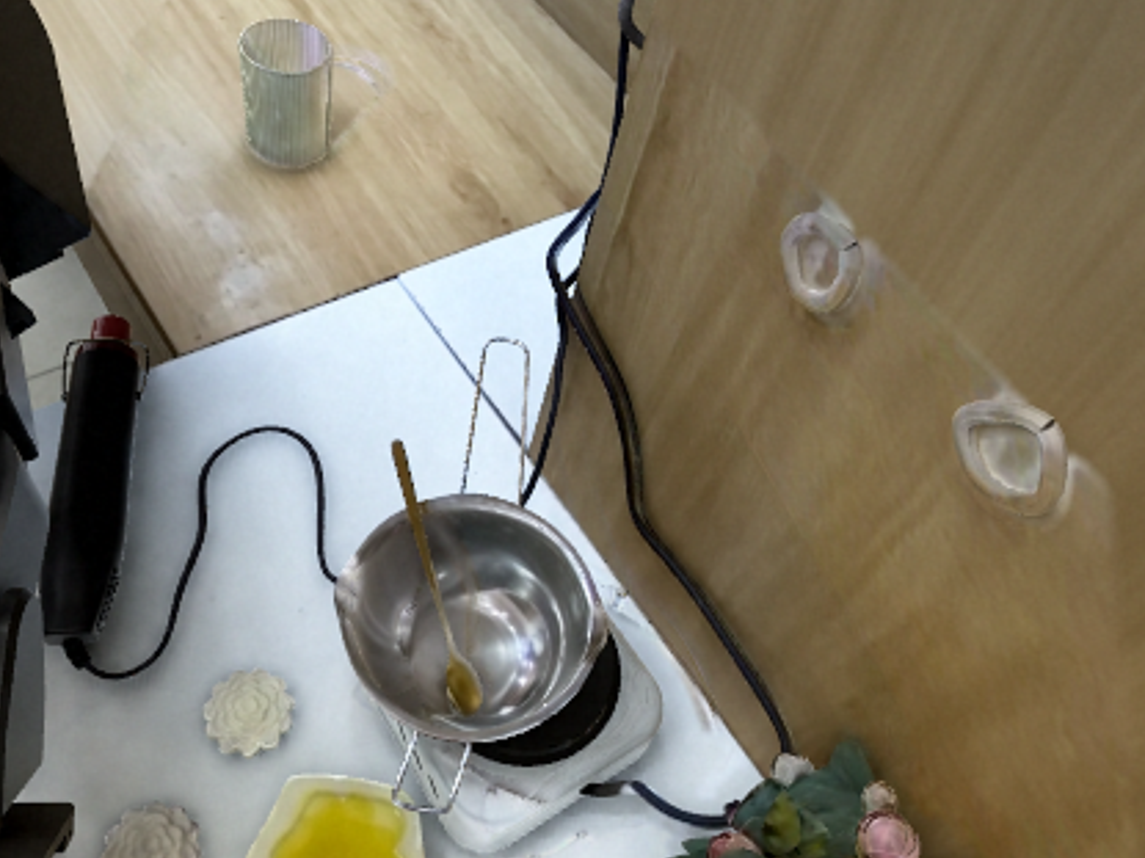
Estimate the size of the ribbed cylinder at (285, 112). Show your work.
Physical size ≈ 11.0 cm
Edges: (285, 20), (285, 164)
Size in the image = 164 - 20 = 144 px
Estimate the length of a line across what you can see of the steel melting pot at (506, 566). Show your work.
Physical size ≈ 12.3 cm
Edges: (337, 614), (570, 545)
Size in the image = √((570 - 337)² + (614 - 545)²) = 243 px
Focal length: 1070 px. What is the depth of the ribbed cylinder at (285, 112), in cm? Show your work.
Depth = focal length × physical size / size in the image = 1070 × 11.0 / 144 = 81.7 cm
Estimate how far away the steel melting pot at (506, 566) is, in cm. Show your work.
Depth = focal length × physical size / size in the image = 1070 × 12.3 / 243 = 54.2 cm
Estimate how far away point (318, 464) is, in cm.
69.4
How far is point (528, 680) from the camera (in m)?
0.561
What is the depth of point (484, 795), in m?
0.541
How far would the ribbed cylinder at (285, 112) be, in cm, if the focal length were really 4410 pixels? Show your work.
Depth = focal length × physical size / size in the image = 4410 × 11.0 / 144 = 336.9 cm
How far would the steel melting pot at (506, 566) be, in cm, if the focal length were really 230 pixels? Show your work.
Depth = focal length × physical size / size in the image = 230 × 12.3 / 243 = 11.6 cm
